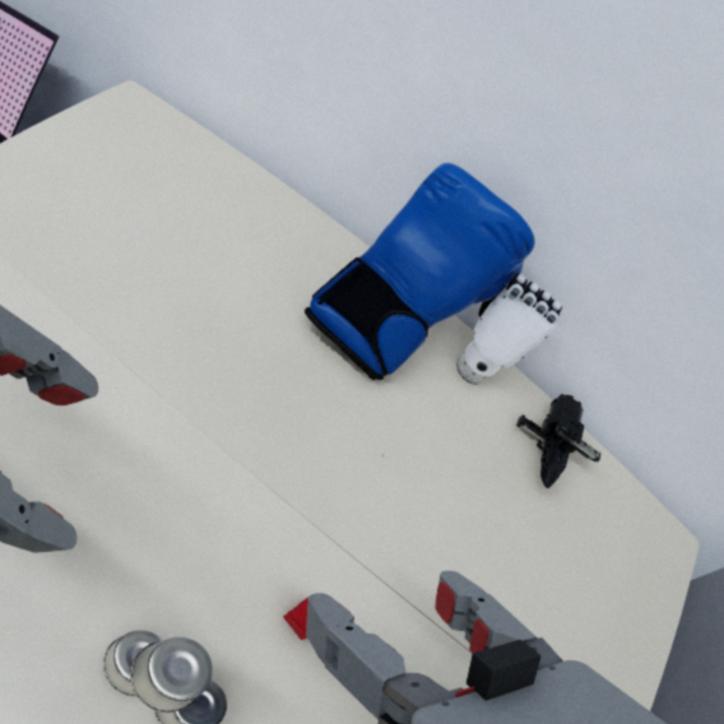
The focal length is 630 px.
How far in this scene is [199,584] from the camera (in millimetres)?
576

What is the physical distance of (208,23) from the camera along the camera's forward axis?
2.727 feet

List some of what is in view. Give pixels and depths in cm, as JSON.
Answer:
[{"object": "blue boxing glove", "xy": [469, 250], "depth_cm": 73.1}, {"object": "white robot hand model", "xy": [504, 335], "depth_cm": 79.0}, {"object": "silver cup", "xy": [157, 674], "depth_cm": 37.2}]

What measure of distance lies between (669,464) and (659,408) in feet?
0.346

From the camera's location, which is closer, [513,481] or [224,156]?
[513,481]

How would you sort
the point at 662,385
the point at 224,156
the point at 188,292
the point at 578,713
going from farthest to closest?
the point at 224,156 > the point at 662,385 > the point at 188,292 > the point at 578,713

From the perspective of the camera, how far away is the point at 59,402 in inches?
17.59

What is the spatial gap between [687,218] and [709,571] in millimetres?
624

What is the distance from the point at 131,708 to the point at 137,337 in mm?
410

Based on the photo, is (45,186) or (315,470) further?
(45,186)

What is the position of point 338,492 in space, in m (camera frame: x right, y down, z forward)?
(-0.026, 0.146, 0.693)

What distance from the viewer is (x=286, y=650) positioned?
574mm

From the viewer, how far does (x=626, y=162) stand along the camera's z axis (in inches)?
26.26

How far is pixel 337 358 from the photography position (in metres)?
0.793

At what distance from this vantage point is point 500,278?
0.762 metres

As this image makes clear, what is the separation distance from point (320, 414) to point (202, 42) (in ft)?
1.960

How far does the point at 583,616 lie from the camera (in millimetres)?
736

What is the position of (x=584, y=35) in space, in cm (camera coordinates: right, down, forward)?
(25.1, -35.9, 60.3)
